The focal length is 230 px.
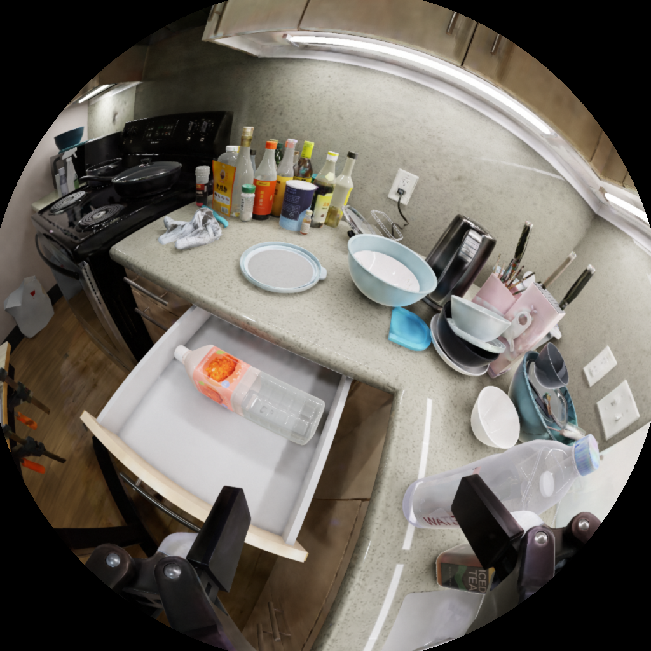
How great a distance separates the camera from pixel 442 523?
17.5 centimetres

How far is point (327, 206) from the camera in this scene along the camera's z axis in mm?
660

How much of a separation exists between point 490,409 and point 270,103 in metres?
1.108

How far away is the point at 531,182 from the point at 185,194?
1180mm

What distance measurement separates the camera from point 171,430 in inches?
13.29

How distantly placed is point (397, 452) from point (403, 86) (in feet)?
3.072

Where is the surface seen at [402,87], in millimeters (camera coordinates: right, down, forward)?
(236, -727, 419)

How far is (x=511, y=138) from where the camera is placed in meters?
0.396

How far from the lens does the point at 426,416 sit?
35.8 centimetres

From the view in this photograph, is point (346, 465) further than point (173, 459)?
Yes

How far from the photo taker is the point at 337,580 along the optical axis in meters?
0.214

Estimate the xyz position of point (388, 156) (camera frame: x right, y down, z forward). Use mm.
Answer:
(203, -547, 603)

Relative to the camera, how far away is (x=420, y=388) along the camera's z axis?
0.395m

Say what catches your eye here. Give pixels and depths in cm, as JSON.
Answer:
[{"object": "light blue bowl", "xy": [373, 285], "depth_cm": 43.8}, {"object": "small dark grey container", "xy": [550, 379], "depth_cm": 31.9}, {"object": "bottle", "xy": [271, 397], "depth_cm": 36.2}, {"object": "oven door", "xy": [85, 286], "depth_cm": 40.6}, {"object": "round lid", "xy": [285, 264], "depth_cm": 52.8}]

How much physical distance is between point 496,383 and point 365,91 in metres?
0.921

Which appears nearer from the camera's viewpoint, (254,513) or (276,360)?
(254,513)

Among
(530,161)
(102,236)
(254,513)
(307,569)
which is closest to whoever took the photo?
(254,513)

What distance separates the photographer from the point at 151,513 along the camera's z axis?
1.957 feet
